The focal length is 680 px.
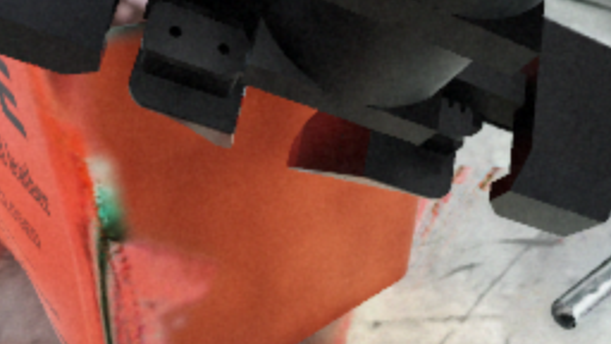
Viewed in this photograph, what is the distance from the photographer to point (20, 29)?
6.22 inches

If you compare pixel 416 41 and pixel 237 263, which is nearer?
pixel 416 41

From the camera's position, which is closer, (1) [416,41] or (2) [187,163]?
(1) [416,41]

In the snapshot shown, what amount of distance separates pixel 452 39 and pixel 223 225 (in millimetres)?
227

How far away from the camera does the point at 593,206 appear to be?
0.188m

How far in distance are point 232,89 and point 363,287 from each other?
288 mm

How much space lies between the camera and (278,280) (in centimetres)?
38.1

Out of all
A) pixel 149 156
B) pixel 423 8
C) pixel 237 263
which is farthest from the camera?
pixel 237 263

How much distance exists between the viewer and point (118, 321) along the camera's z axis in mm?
334

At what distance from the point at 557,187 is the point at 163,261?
7.99 inches

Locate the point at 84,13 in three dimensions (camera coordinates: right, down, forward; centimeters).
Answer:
(-4.7, -3.4, 15.6)

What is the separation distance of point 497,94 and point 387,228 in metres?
0.258

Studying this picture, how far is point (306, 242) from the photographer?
38.4 cm

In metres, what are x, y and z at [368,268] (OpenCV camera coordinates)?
(0.042, 0.064, 0.447)

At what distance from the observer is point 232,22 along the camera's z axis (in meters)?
0.183

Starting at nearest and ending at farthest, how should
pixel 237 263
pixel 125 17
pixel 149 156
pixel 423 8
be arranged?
pixel 423 8
pixel 149 156
pixel 237 263
pixel 125 17

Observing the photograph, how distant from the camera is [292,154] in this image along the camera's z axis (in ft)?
0.859

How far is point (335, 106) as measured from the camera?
6.50 inches

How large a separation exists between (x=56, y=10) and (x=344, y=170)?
91 millimetres

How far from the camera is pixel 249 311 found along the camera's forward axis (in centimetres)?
37.8

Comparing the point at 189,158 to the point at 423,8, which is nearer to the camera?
the point at 423,8

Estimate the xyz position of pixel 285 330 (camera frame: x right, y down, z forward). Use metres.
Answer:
(-0.012, 0.096, 0.412)

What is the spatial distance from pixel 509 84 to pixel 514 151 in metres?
0.019
